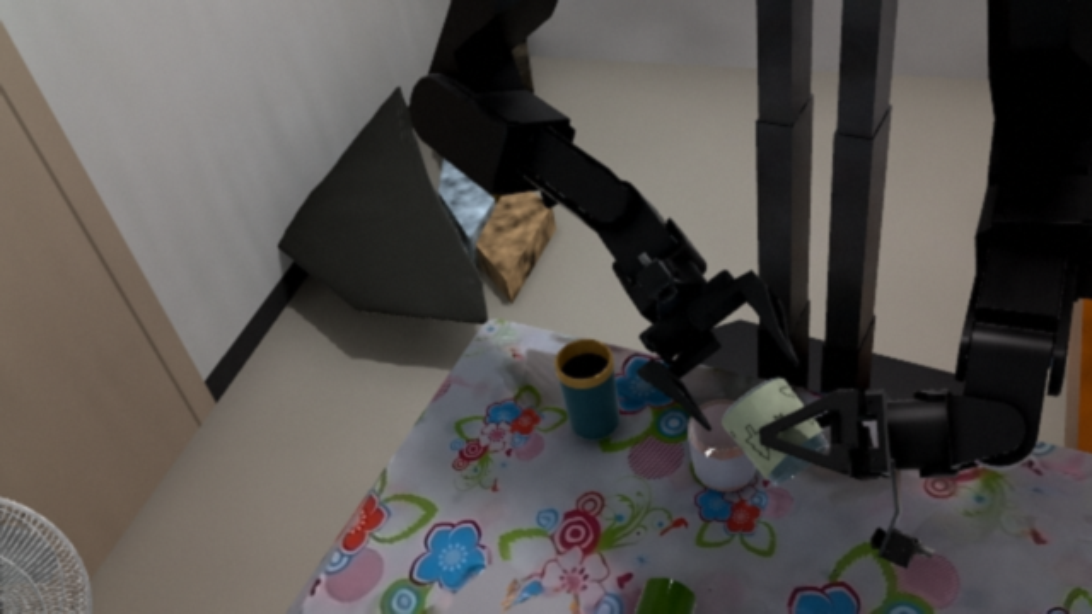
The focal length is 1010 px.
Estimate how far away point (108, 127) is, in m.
1.948
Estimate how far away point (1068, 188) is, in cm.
89.8
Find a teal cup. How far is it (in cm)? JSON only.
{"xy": [596, 372], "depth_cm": 114.3}
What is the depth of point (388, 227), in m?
2.449
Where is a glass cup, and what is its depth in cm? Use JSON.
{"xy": [753, 413], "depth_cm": 85.4}
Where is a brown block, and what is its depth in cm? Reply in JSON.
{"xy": [522, 214], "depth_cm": 257.0}
